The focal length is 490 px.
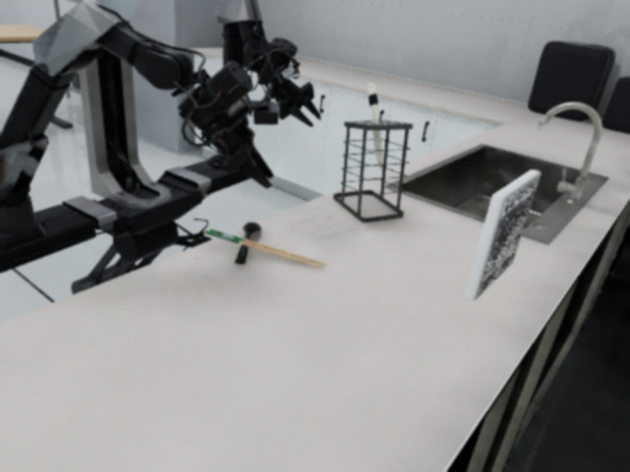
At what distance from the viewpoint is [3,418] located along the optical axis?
563 millimetres

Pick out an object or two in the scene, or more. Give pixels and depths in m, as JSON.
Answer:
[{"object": "wooden chopstick", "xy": [220, 234], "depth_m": 0.954}, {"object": "dark gray rack", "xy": [354, 124], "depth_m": 1.102}, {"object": "faucet", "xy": [578, 188], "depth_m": 1.356}]

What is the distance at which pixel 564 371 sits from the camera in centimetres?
195.5

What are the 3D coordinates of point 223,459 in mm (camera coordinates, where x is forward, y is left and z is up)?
(543, 101, -247)

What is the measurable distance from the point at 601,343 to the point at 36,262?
8.444 feet

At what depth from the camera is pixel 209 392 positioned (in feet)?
2.059

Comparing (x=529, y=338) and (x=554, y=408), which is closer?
(x=529, y=338)

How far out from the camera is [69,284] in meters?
2.162

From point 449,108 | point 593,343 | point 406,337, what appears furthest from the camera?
point 449,108

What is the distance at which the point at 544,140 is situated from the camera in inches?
78.77

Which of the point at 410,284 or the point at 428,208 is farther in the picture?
the point at 428,208

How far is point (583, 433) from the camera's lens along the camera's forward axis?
167.8 cm

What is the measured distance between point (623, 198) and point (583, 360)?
872 millimetres

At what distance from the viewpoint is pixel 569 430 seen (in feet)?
5.517

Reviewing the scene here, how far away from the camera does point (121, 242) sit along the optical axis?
1294 millimetres

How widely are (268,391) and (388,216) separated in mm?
615

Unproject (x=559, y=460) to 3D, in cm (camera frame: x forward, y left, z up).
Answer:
(156.7, -77.8, -71.5)

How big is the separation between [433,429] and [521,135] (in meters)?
1.724
